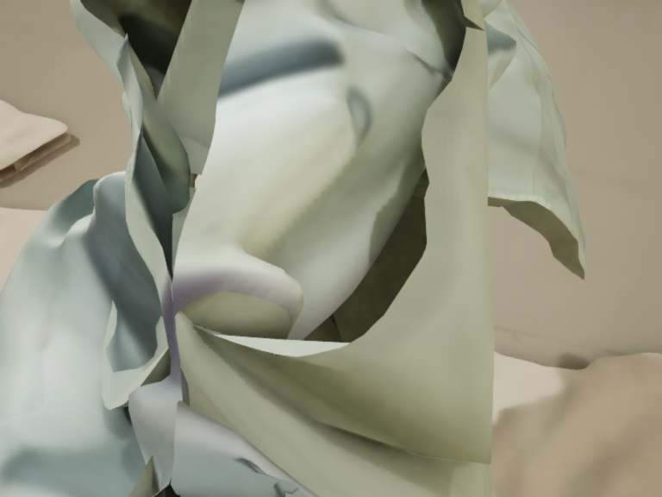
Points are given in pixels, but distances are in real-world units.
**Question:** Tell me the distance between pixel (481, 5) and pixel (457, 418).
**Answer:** About 13.4 centimetres apart.

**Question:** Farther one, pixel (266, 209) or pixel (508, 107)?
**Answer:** Pixel (508, 107) is further.

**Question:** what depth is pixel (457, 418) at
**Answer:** I'd say 13.1 centimetres.

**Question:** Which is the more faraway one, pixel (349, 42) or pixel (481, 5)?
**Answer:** I think pixel (481, 5).

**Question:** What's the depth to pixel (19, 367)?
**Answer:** The depth is 15.8 centimetres.

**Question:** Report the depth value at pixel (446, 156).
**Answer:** 14.3 centimetres, roughly.

